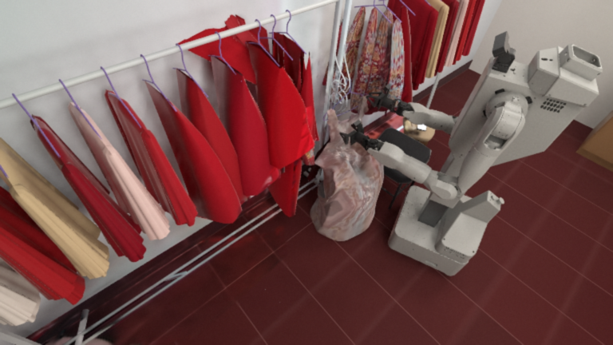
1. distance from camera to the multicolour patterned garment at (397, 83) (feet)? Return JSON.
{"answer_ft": 6.2}
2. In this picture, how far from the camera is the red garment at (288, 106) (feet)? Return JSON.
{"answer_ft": 4.8}
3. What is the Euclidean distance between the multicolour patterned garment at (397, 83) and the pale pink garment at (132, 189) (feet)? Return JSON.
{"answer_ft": 5.1}
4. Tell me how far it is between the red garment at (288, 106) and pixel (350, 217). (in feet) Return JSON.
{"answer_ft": 3.3}
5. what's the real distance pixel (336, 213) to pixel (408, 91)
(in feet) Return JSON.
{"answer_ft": 3.1}
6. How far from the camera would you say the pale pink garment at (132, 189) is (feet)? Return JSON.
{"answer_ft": 3.5}
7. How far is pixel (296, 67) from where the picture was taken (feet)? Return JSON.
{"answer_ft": 5.0}
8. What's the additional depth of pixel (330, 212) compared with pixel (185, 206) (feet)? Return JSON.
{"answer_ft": 2.8}
